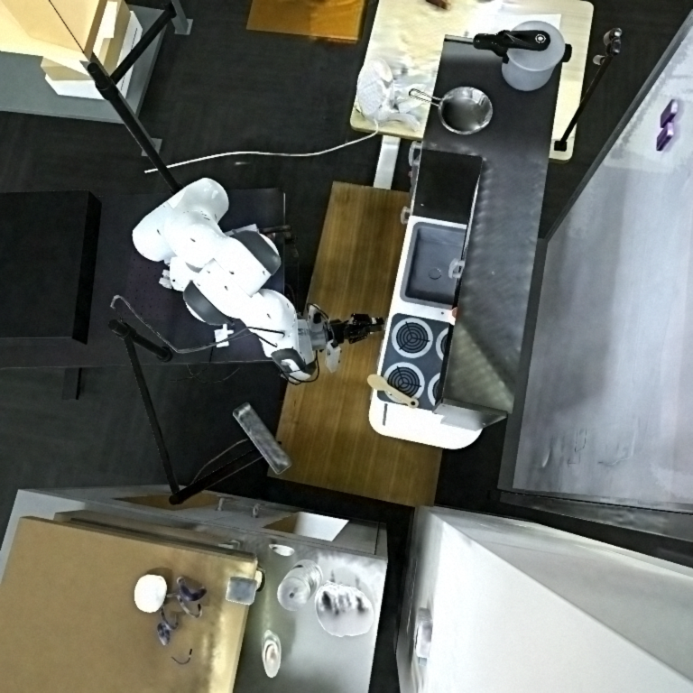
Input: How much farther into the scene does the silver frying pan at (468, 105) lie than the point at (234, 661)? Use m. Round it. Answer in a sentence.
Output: From the viewpoint, the silver frying pan at (468, 105) is farther than the point at (234, 661) by approximately 0.3m.
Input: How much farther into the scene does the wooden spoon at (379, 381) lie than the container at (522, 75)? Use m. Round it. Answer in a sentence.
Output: From the viewpoint, the wooden spoon at (379, 381) is farther than the container at (522, 75) by approximately 0.3m.
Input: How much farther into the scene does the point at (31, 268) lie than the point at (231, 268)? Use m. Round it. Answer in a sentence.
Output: From the viewpoint, the point at (31, 268) is farther than the point at (231, 268) by approximately 0.6m.
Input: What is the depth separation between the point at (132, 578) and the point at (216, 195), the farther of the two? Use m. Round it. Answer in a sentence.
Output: The depth of the point at (216, 195) exceeds that of the point at (132, 578) by 0.3m.
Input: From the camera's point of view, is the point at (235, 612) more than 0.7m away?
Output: yes
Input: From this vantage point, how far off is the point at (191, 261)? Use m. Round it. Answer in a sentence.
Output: The z-distance from the camera to the point at (191, 261) is 1.1m.
